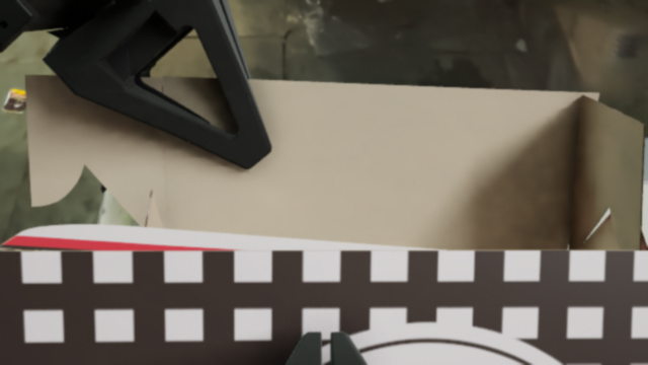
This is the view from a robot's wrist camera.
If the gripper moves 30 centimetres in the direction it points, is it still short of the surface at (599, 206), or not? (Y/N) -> N.
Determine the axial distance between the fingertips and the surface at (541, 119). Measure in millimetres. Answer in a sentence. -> The axial distance from the jaws to the surface at (541, 119) is 145 millimetres.
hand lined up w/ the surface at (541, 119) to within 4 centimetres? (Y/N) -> N.
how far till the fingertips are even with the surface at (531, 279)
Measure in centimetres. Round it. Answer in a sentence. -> Counting only the direction the gripper points, the surface at (531, 279) is ahead of the jaw tips by 1 centimetre.
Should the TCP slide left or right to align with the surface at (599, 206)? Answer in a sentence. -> Relative to the gripper, the surface at (599, 206) is on the right.
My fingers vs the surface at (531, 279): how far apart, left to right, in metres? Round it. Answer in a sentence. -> The side offset from the fingertips to the surface at (531, 279) works out to 0.04 metres to the right.
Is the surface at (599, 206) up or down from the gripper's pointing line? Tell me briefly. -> You'd move down.
